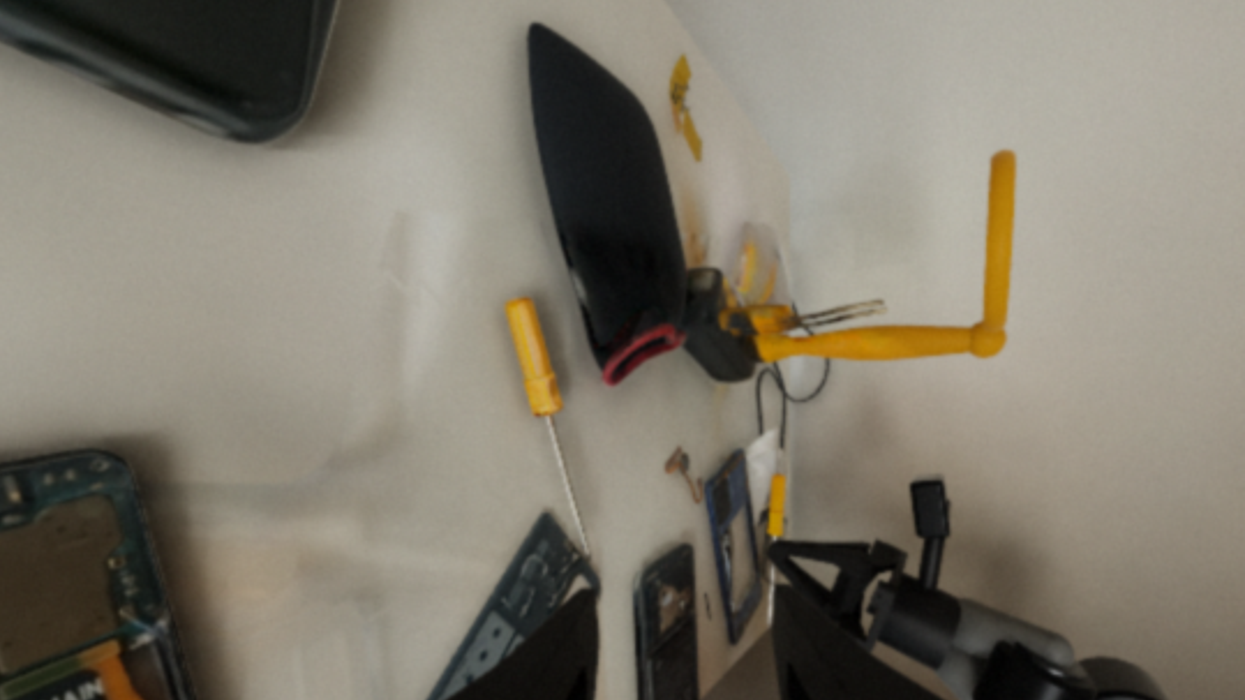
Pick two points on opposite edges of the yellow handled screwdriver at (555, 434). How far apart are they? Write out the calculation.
Physical size ≈ 13.6 cm
Opposite edges: (516, 298), (591, 561)
Apparent size = √((591 - 516)² + (561 - 298)²) = 273 px
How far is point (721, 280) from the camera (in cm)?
36.8
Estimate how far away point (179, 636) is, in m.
0.140
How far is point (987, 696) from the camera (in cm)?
36.1
